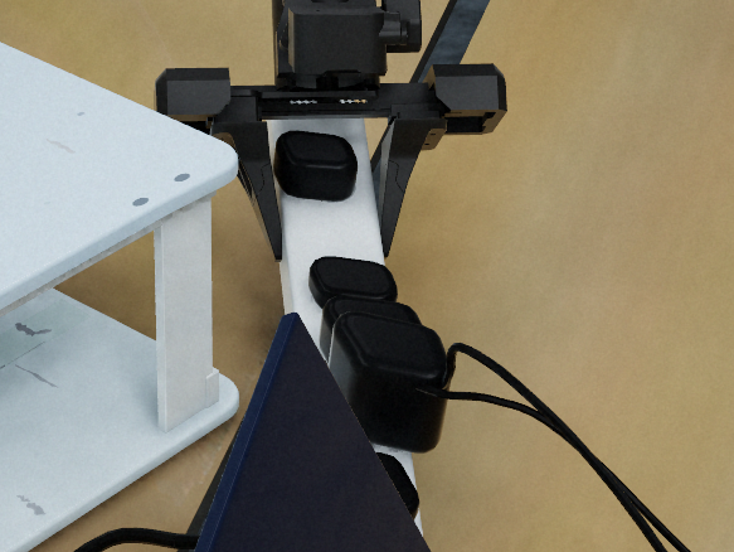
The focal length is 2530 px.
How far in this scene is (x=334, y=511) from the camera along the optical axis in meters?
0.983

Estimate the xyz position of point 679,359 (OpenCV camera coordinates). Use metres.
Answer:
(0.171, 0.046, 1.382)

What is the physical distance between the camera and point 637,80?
1.654m

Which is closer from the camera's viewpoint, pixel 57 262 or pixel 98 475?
pixel 57 262

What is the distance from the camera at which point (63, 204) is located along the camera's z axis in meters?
1.207

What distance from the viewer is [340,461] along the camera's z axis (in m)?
1.002

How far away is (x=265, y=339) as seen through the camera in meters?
1.388

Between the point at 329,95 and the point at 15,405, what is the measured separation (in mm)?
233

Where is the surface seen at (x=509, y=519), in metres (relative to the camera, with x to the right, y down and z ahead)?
(0.071, 0.121, 1.259)

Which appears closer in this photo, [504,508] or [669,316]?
[504,508]

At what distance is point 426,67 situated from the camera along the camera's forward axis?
1.663m

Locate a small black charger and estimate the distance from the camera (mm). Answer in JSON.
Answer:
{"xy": [307, 177], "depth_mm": 1346}

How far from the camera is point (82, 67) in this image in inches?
64.89

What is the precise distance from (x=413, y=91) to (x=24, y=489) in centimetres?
30.6

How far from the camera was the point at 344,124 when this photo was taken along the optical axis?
55.63 inches

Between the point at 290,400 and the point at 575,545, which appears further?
the point at 575,545

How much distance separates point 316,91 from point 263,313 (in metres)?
0.131

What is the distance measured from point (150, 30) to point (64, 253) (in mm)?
546
